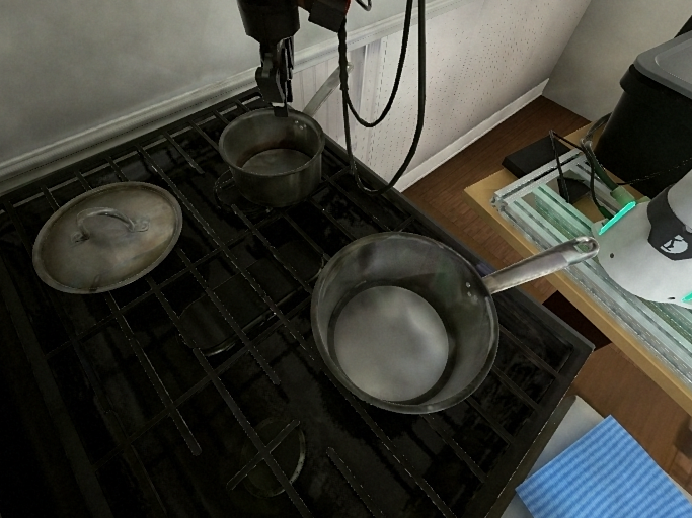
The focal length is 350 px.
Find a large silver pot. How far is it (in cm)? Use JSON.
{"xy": [431, 300], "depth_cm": 47.1}
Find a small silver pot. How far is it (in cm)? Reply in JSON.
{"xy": [276, 179], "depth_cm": 49.5}
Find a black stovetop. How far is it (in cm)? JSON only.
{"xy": [49, 383], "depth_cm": 39.3}
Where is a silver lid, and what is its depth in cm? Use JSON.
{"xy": [88, 258], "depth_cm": 47.8}
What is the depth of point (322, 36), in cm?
88.5
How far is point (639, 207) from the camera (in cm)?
54.7
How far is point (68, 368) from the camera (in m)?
0.45
